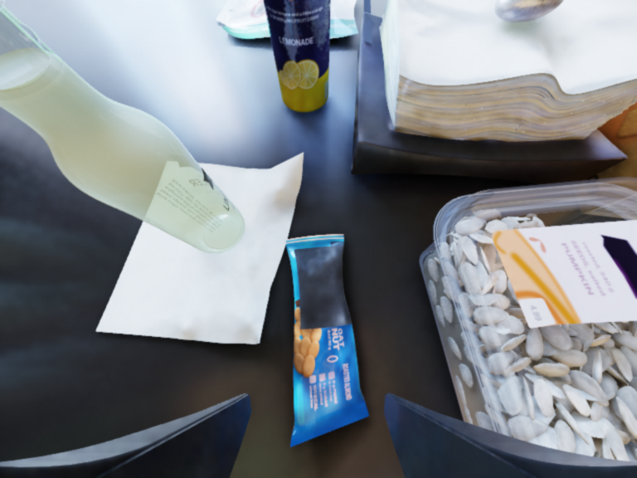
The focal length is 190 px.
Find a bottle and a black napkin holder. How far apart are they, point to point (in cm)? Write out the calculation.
Bottle: at (76, 118), depth ≈ 6.7 cm
Black napkin holder: at (531, 162), depth ≈ 16.3 cm
Gap in the image plane ≈ 26.4 cm
Depth gap = 16.3 − 6.7 = 9.6 cm
Distance = √(gap in the image plane² + depth gap²) = √(26.4² + 9.6²) = 28.1 cm
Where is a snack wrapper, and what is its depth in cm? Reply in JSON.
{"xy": [318, 301], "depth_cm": 14.8}
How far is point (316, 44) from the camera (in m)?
0.175
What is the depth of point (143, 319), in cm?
15.5
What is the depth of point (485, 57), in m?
0.141
